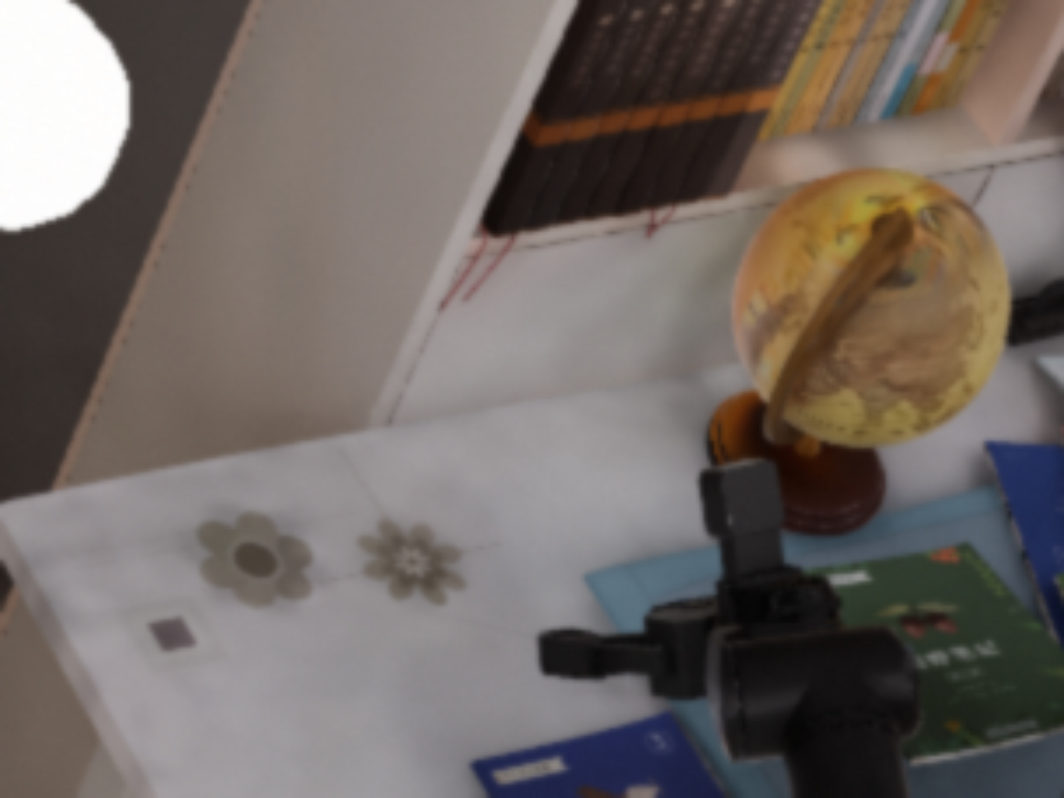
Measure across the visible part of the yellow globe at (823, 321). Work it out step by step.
True span ≈ 18.7 cm
Edge pixels: (746, 255), (942, 423)
Apparent span = √((942 − 746)² + (423 − 255)²) = 258 px
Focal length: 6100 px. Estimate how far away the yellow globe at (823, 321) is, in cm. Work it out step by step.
Distance = focal length × true span ÷ apparent span = 6100 × 18.7 ÷ 258 = 442.1 cm
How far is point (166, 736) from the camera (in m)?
4.10
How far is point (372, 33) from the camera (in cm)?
433.1
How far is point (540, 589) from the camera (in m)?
4.34
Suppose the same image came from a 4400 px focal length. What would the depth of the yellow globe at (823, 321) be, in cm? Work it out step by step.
Distance = focal length × true span ÷ apparent span = 4400 × 18.7 ÷ 258 = 318.9 cm
